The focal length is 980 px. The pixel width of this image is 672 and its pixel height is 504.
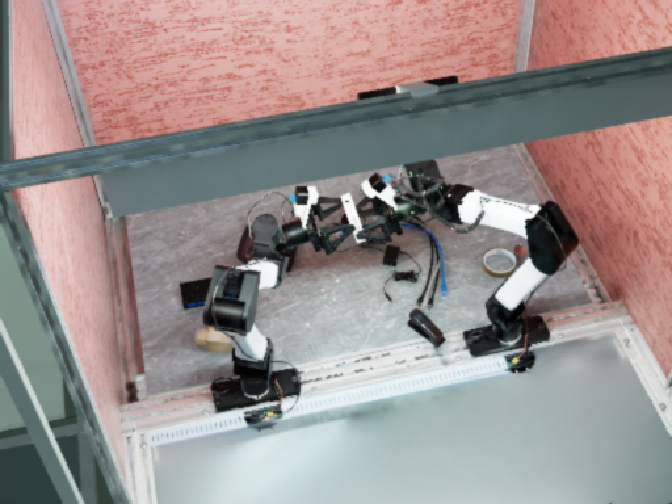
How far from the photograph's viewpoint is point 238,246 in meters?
2.599

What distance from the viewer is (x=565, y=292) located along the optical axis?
2455 millimetres

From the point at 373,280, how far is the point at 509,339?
1.279ft

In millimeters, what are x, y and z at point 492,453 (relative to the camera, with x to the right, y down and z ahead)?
(342, 439, 2146)

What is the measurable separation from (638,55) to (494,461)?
0.990 m

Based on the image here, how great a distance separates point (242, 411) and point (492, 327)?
0.625 m

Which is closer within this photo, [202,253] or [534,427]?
[534,427]

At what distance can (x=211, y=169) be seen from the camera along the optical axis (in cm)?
145.9

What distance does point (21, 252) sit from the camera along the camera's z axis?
148.5 centimetres

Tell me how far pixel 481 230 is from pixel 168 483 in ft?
3.444

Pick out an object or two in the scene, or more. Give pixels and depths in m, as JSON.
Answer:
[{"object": "black stapler", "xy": [424, 326], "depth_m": 2.349}, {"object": "tape roll", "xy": [513, 268], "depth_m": 2.491}]

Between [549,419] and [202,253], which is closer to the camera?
[549,419]

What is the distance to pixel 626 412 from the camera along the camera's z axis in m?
2.205

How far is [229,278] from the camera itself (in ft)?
6.495

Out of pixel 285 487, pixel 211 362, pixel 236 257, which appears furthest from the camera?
pixel 236 257

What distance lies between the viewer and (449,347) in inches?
92.56

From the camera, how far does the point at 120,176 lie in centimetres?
142.8

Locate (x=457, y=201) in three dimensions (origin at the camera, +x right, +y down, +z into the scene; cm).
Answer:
(26.2, -10.9, 212.7)
